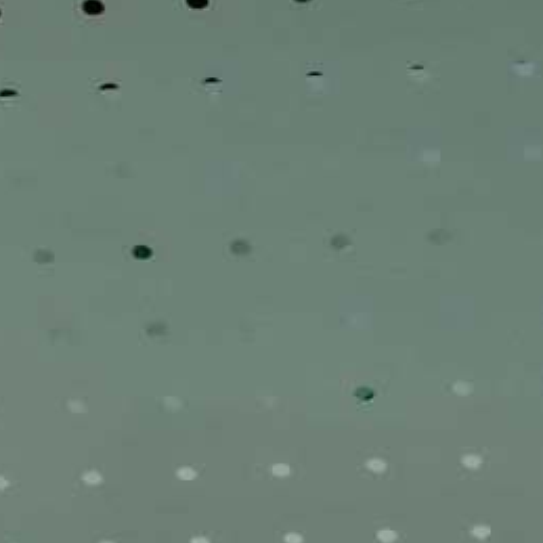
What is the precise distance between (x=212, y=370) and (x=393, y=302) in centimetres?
5.4

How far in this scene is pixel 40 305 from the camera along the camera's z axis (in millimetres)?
1033

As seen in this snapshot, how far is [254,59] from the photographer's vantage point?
0.976 m

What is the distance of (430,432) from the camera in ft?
3.445

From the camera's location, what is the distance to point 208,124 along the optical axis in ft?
3.248

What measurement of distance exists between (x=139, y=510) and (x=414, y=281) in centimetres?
11.3

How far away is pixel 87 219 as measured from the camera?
1013 mm

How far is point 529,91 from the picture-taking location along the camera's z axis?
3.199 ft

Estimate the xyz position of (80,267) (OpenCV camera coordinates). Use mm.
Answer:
(-49, -1, 1023)

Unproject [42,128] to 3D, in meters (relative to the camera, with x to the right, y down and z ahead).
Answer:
(-0.058, -0.036, 0.995)

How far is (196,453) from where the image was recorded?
1062 mm

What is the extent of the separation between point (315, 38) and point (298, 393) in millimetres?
117

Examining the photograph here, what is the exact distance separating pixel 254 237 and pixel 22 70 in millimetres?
77

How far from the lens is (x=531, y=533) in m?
1.070

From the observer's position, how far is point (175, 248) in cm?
101.7

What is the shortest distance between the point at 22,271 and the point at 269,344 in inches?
2.67

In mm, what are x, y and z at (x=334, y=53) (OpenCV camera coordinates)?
(16, -54, 973)
